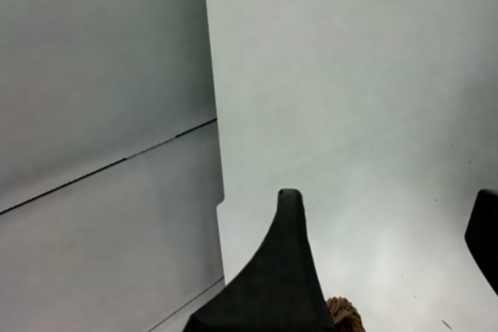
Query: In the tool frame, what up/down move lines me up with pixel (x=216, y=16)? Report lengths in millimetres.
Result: You'd move 34 mm up.
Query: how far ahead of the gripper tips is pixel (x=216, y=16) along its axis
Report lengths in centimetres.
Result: It's 31.7 cm.
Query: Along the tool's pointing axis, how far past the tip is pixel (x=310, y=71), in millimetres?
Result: Approx. 217 mm.
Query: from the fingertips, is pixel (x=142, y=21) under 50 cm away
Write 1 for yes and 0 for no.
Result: 1
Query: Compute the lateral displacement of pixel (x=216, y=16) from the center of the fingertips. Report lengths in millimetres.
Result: Maybe 89 mm left.
